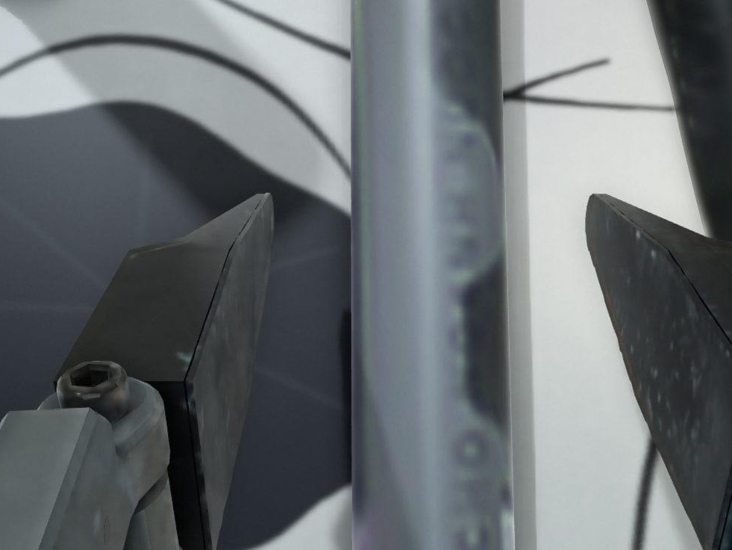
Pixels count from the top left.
Query: Need the farther of the spot at (245,110) and the spot at (467,433) from the camera.
Result: spot at (245,110)
Query: Please report the distance between the lens and the spot at (56,72). In centimetres, please. Number only.
Result: 16.5
Query: How far back from the lens is the spot at (12,515) in centimetres? Number only.
Result: 4.8
Query: Am I right that the spot at (638,280) is closer to the camera than the spot at (109,352), or not? True or false?
Result: false
Query: Depth of the spot at (304,301) from the viewer in centimetres? Number only.
Result: 15.9
